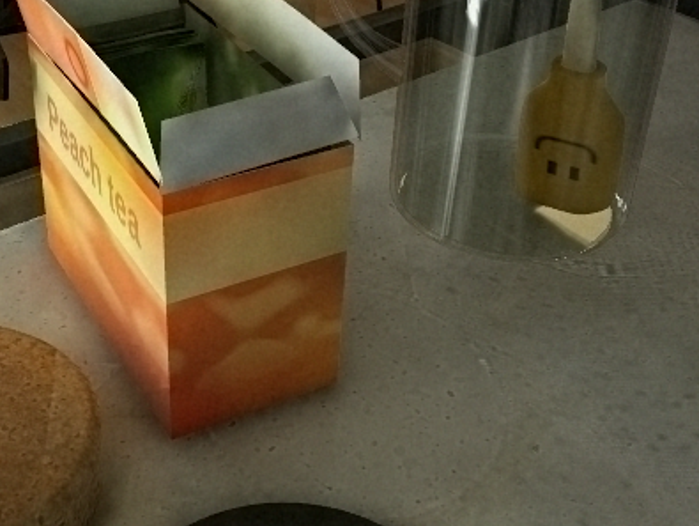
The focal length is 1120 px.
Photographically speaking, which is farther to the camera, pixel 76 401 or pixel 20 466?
pixel 76 401

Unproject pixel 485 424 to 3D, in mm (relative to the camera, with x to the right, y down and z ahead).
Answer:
(50, 60, 429)

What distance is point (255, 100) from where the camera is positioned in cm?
35.3

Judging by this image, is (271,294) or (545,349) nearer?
(271,294)

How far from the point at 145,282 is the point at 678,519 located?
0.199 m

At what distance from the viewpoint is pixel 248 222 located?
0.371 m

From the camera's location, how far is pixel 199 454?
40.5 cm

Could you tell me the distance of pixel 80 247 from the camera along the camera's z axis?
45.1 cm

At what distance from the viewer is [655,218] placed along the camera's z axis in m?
0.552

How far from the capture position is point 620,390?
0.449 m

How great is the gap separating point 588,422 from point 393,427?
73mm

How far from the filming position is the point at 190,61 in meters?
0.457

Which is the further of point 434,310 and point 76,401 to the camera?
point 434,310

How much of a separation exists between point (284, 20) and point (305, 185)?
66mm

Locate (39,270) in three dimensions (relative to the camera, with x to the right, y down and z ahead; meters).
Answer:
(-0.138, 0.003, 0.488)

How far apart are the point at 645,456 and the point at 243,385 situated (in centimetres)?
14.8

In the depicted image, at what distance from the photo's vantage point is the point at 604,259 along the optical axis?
0.521 meters
